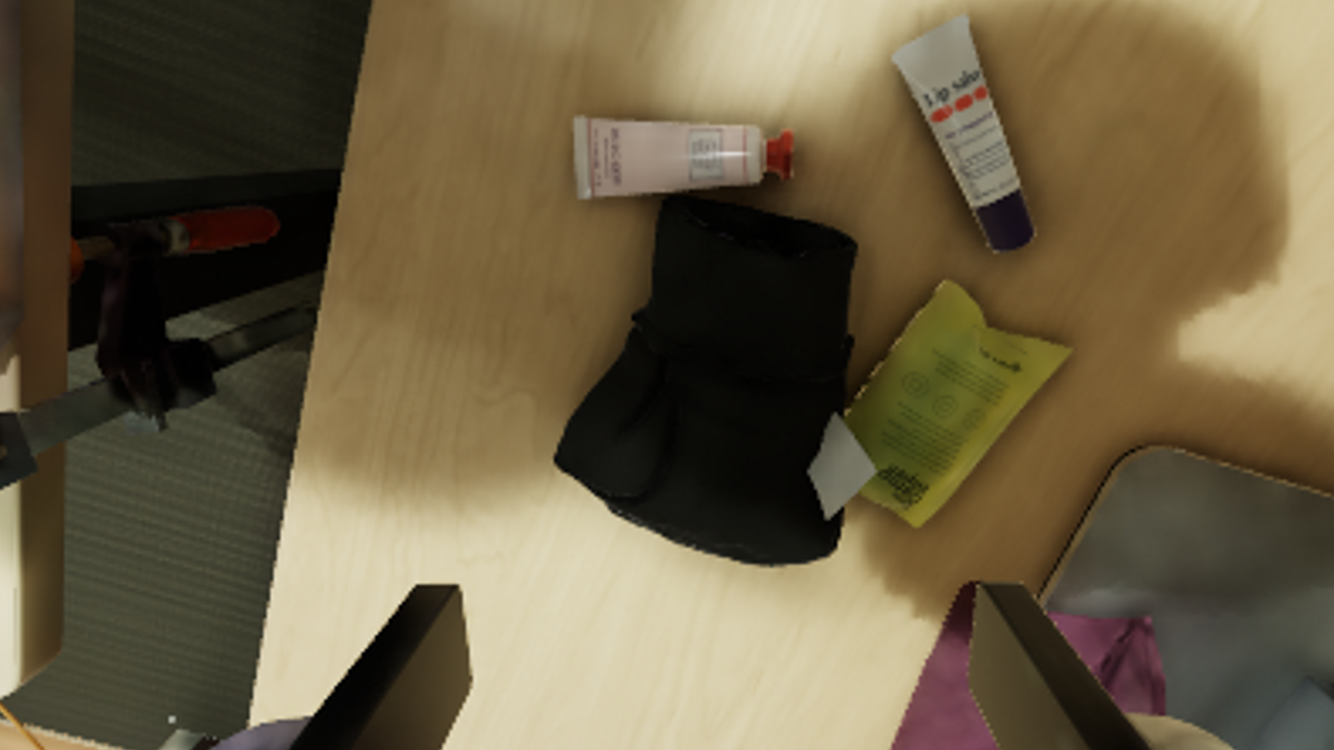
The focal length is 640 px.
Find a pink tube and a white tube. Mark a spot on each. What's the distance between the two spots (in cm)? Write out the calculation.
Pink tube: at (731, 153), depth ≈ 22.4 cm
White tube: at (957, 86), depth ≈ 22.2 cm
Gap across the image ≈ 8.2 cm
Depth gap = 22.4 - 22.2 = 0.2 cm
Straight-line distance = sqrt(gap across the image^2 + depth gap^2) = sqrt(8.2^2 + 0.2^2) = 8.2 cm
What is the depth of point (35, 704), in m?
1.325
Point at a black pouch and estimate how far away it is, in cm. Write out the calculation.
Position in the image: (694, 390)
Edges: (678, 546), (818, 223)
Span in pixels = sqrt((818 - 678)^2 + (546 - 223)^2) = 352 px
Real span ≈ 13.5 cm
Distance = focal length * real span / span in pixels = 640 * 13.5 / 352 = 24.5 cm
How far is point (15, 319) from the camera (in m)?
0.259
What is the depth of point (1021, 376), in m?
0.255
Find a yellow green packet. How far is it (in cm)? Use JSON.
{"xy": [960, 386], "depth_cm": 25.0}
